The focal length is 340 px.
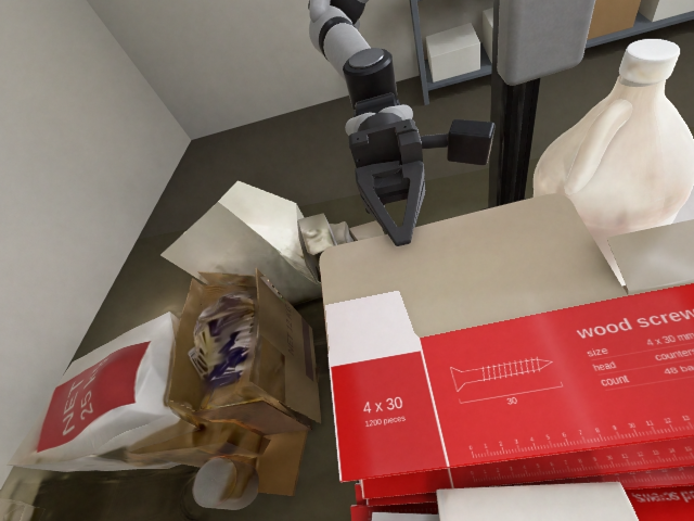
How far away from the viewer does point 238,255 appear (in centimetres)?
151.8

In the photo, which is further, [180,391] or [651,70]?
[180,391]

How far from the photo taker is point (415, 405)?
0.843 feet

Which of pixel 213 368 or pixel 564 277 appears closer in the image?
pixel 564 277

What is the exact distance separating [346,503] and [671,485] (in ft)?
3.956

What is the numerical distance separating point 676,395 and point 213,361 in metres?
1.218

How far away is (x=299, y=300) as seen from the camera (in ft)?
5.783

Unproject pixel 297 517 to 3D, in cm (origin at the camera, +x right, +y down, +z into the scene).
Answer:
(-17.6, 91.6, 121.6)

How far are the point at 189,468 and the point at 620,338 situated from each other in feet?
5.536

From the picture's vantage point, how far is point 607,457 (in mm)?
254

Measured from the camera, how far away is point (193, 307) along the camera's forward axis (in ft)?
4.345

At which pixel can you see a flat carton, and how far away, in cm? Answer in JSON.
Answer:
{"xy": [435, 383], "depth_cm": 26.1}

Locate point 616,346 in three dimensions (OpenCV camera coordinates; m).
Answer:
(0.189, 0.060, 0.238)

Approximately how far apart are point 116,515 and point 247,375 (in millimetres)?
1028

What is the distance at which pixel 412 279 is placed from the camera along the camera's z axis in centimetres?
30.7

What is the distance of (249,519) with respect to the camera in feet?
4.123

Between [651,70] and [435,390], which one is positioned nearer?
[435,390]

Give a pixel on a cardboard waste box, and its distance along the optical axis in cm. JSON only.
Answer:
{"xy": [222, 335], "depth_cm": 120.5}

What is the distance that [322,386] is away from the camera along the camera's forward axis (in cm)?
147.5
